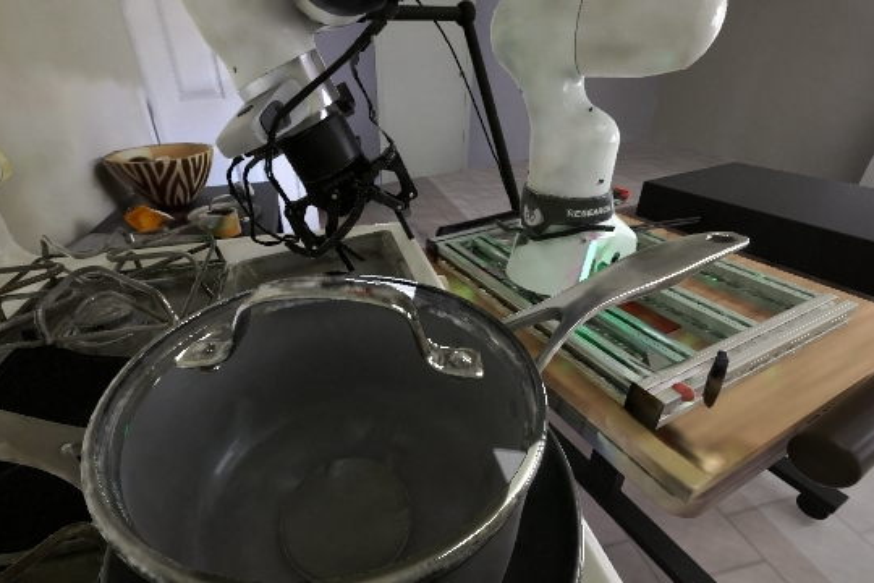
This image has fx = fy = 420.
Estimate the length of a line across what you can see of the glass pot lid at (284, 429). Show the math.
Actual size ≈ 15.6 cm
Endpoints: (87, 429), (548, 429)
Size in the image = 548 - 87 = 461 px
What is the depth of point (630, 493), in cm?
124.7
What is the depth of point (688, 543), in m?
1.12
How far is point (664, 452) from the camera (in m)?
0.43
